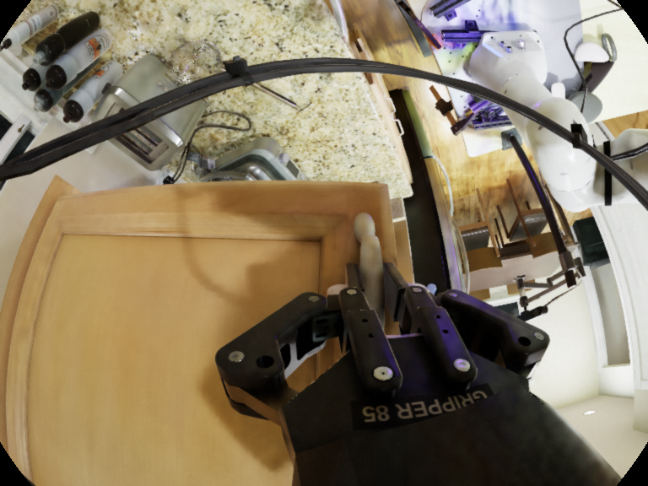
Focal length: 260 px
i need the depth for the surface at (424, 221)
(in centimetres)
About 96.3 cm
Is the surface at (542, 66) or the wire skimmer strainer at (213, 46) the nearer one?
The surface at (542, 66)
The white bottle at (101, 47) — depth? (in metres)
About 0.356 m
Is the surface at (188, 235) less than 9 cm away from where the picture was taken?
No
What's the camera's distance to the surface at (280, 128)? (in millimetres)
About 739 mm
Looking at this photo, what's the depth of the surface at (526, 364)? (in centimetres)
About 7.2 cm
